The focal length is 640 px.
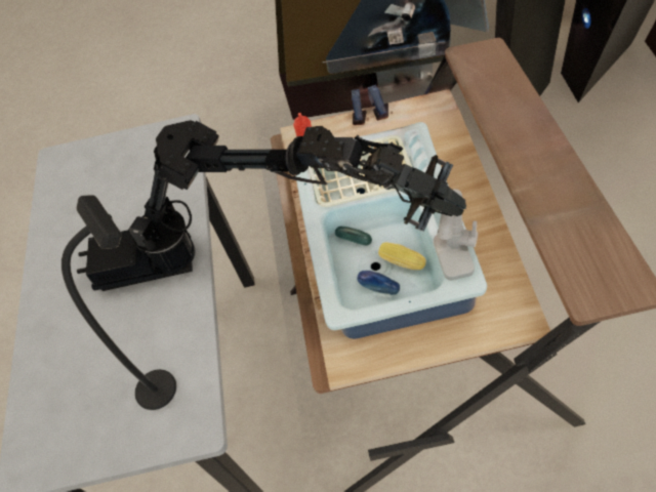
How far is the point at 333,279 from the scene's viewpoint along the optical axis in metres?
1.07

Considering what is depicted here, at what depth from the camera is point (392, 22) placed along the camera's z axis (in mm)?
1628

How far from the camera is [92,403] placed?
44.29 inches

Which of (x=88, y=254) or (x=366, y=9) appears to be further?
(x=366, y=9)

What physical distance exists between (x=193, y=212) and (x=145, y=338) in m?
0.29

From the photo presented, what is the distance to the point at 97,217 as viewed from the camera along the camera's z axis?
34.47 inches

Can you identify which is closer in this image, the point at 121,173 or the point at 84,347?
the point at 84,347

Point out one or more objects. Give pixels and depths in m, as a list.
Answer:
- dark green cucumber (347, 236): 1.154 m
- yellow corn cob (405, 254): 1.099 m
- yellow dish rack (322, 201): 1.157 m
- clamp (380, 114): 1.371 m
- dark blue case (424, 23): 1.610 m

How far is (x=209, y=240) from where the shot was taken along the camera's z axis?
4.258ft

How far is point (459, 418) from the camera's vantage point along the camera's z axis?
1.22m

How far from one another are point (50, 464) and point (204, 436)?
0.26 metres

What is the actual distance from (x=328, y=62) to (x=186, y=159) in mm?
752

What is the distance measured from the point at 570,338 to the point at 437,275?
23.6cm

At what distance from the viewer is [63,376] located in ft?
3.82

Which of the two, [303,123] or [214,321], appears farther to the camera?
[303,123]

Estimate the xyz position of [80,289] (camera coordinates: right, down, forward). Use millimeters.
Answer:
(-481, 85, 1267)

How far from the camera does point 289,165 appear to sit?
86.6cm

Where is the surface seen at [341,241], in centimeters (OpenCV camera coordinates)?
(2.6, -0.9, 117.5)
